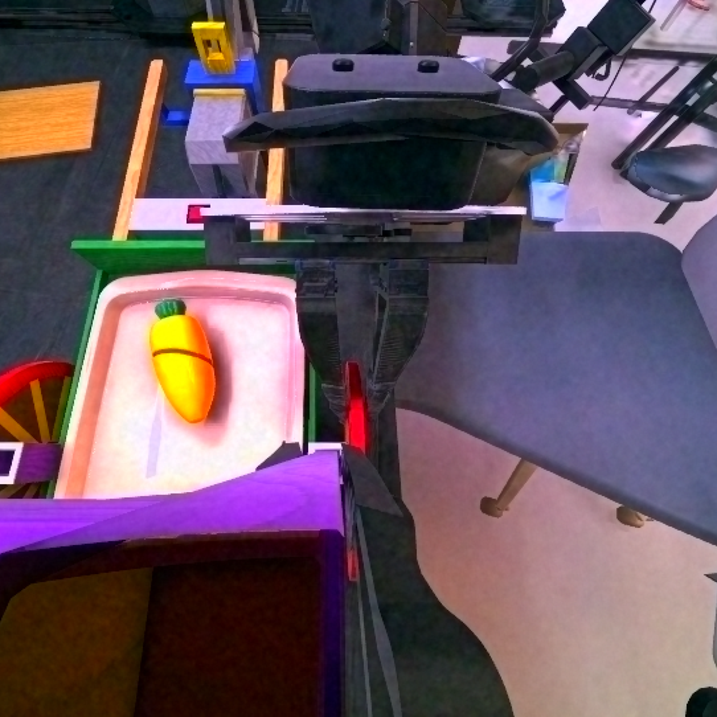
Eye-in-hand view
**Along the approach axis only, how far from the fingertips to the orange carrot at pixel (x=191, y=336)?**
10.2 cm

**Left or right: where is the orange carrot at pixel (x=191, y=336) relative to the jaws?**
left

